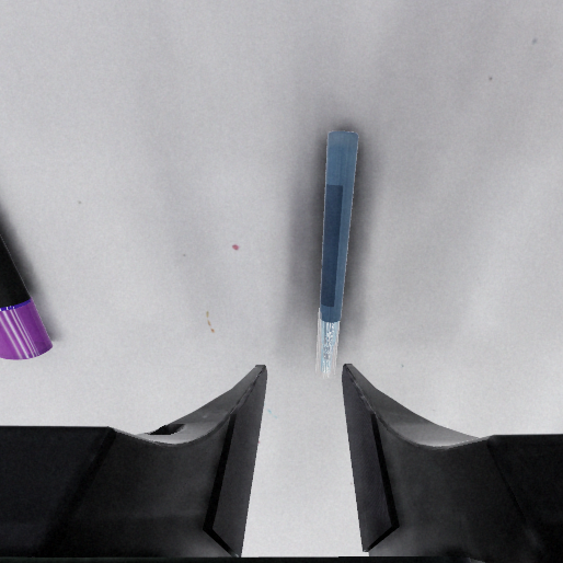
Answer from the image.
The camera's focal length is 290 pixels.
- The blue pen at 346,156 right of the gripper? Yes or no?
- yes
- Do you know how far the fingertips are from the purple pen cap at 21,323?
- approximately 140 mm
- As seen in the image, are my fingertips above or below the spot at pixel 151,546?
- above
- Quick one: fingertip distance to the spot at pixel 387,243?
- approximately 68 mm
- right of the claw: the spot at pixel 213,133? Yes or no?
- no
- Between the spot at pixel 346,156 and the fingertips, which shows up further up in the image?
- the spot at pixel 346,156
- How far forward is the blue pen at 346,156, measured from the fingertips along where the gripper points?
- approximately 33 mm
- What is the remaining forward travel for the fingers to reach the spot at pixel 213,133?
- approximately 48 mm
